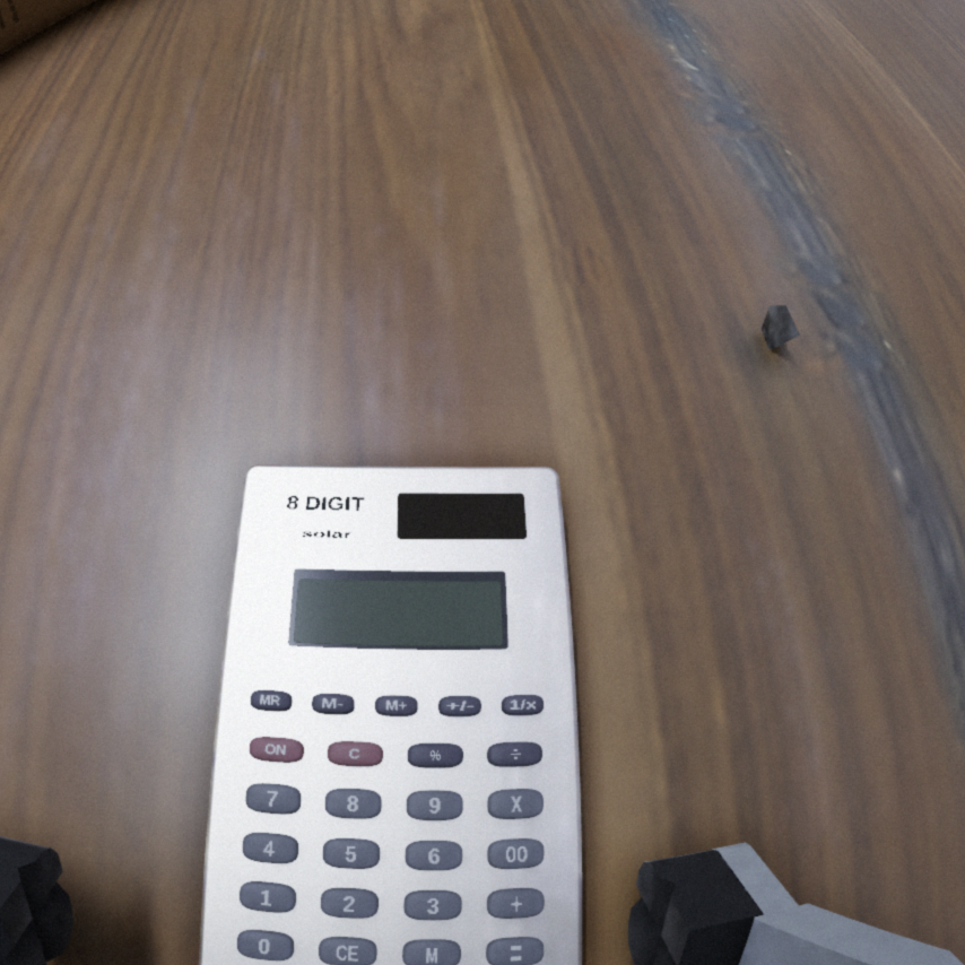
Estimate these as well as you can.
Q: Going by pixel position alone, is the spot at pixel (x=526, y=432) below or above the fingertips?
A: above
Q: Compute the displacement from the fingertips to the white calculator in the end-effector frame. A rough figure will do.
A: right 1 cm / up 3 cm / forward 3 cm
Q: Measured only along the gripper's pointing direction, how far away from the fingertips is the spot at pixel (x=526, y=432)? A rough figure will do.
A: about 6 cm
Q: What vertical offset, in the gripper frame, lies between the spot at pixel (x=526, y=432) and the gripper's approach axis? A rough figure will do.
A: up 6 cm
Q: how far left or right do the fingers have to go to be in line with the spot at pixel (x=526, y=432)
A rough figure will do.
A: right 3 cm
